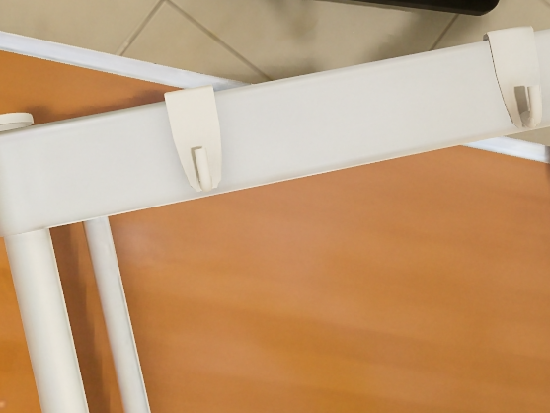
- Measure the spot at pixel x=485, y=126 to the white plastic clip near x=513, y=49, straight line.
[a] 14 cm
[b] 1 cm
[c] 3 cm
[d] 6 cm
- [c] 3 cm
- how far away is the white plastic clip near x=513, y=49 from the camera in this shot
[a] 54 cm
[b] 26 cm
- [b] 26 cm
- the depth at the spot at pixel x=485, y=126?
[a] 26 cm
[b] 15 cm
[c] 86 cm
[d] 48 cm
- [a] 26 cm
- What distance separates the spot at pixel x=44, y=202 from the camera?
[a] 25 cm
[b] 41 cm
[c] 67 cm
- [a] 25 cm
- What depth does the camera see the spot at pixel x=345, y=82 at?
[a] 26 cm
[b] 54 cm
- [a] 26 cm
